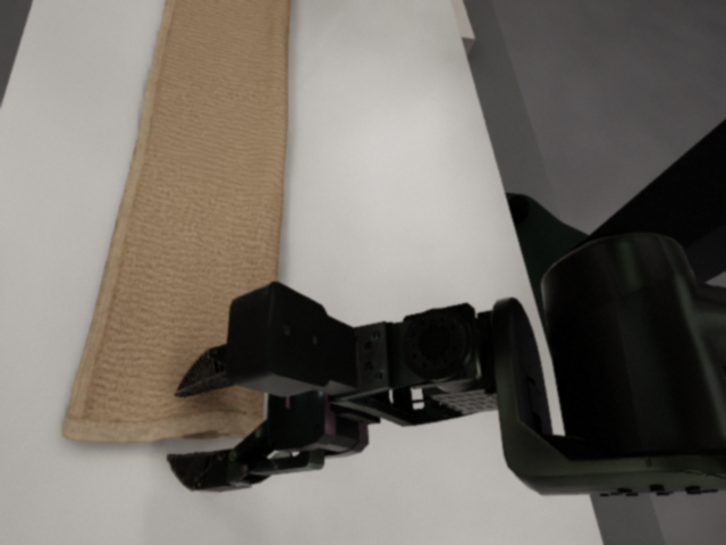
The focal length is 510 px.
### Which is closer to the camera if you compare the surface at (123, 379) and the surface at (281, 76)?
the surface at (123, 379)

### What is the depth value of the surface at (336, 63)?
28.3 in

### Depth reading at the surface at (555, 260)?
49.7 in

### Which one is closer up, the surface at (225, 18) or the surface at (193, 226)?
the surface at (193, 226)

